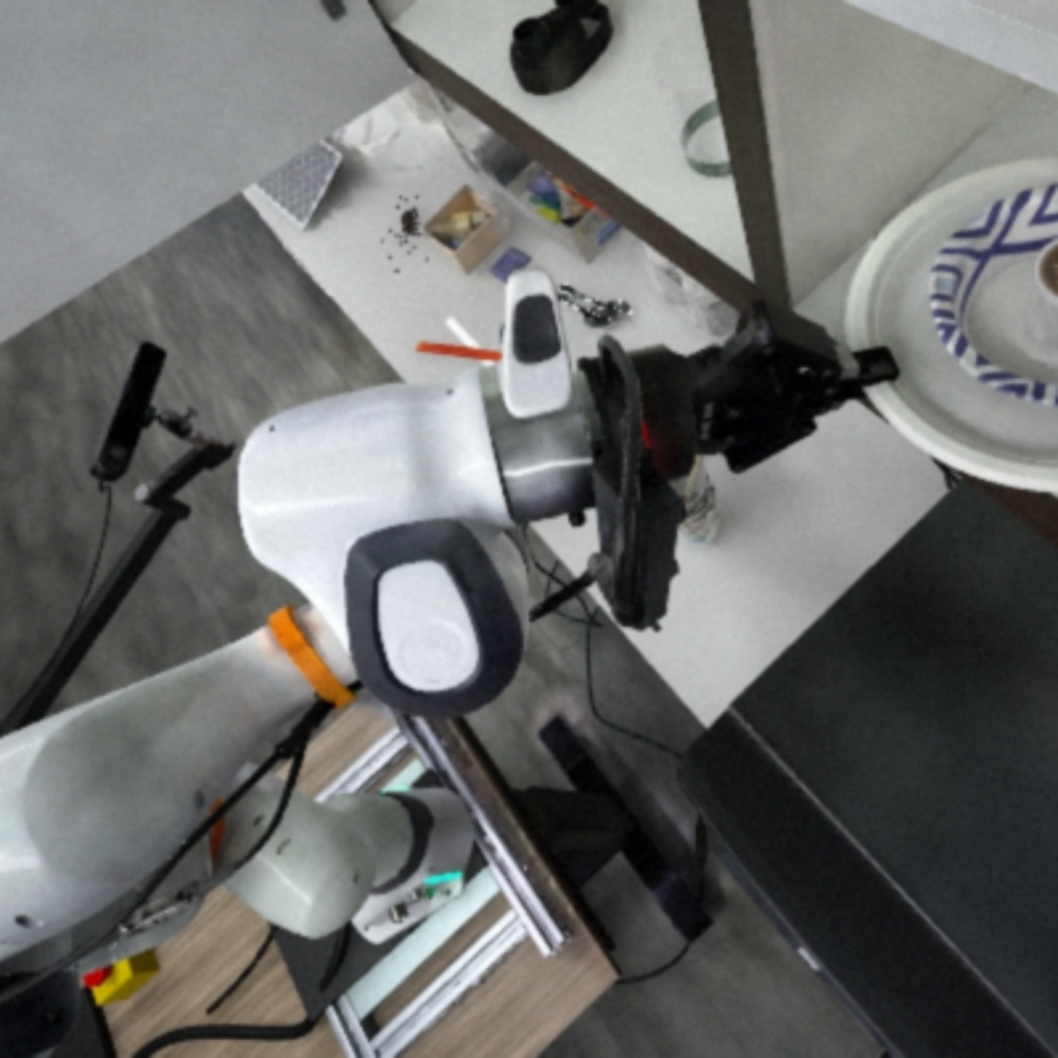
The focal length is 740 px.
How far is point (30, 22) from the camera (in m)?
0.66
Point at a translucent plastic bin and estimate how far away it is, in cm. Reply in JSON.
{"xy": [580, 236], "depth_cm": 139.9}
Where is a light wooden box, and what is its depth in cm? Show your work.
Position in the image: (466, 197)
Edges: (442, 204), (491, 253)
Size in the image = sqrt((491 - 442)**2 + (253 - 204)**2) = 69 px
Actual size ~ 15.4 cm
Distance = focal length * actual size / size in the image = 740 * 15.4 / 69 = 165.2 cm
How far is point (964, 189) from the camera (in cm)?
45.8
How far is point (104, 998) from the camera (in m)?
1.12
